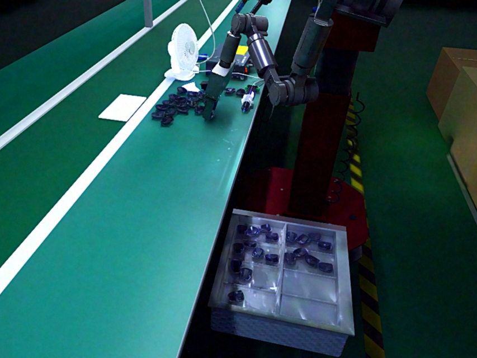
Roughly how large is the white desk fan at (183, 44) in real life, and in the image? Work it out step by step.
Physical span: about 21.1 cm
Edge pixels: (179, 79), (186, 24)
Span in the image = sqrt((186 - 179)^2 + (79 - 24)^2) = 55 px
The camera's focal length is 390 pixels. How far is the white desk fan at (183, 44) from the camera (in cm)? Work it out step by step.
Depth = focal length * physical span / span in the image = 390 * 21.1 / 55 = 149.6 cm
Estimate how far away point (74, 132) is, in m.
1.251
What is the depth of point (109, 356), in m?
0.653
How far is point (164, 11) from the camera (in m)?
2.472
